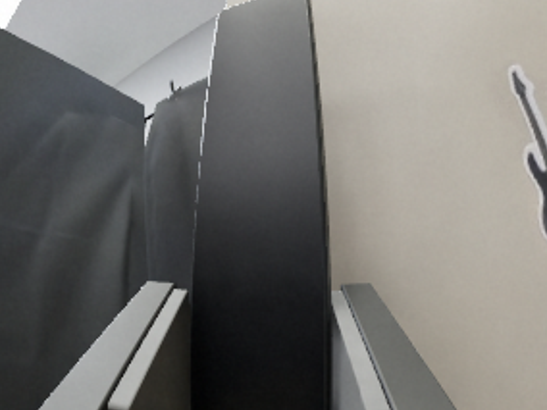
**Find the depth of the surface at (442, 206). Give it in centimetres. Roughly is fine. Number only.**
9

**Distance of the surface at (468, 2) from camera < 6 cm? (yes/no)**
No.

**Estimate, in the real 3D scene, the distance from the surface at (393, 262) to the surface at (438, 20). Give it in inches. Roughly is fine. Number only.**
4

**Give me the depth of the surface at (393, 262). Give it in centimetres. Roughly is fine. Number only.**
9

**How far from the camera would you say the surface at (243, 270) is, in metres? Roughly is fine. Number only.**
0.07

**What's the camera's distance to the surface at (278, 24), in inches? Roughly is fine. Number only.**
3

